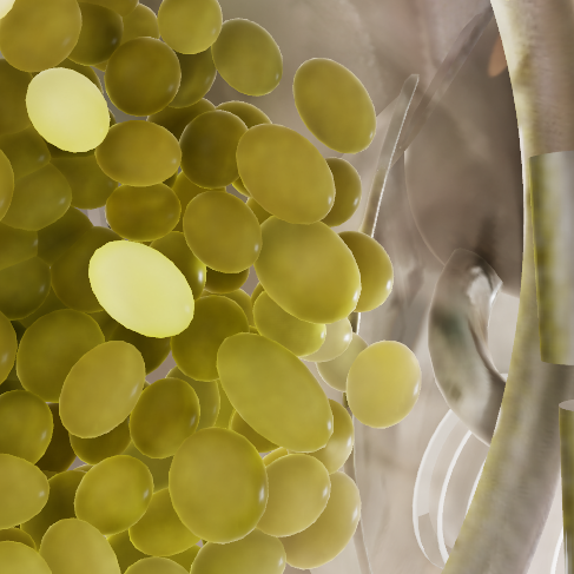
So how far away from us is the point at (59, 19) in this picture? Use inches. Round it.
Approximately 7 inches.
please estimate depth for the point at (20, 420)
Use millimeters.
Approximately 205 millimeters.
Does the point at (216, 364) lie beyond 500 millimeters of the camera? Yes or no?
No.
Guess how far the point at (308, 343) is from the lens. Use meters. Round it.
Approximately 0.22 meters.
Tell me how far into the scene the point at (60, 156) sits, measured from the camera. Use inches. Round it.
Approximately 8 inches.
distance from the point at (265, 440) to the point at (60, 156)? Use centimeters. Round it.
Approximately 8 centimeters.
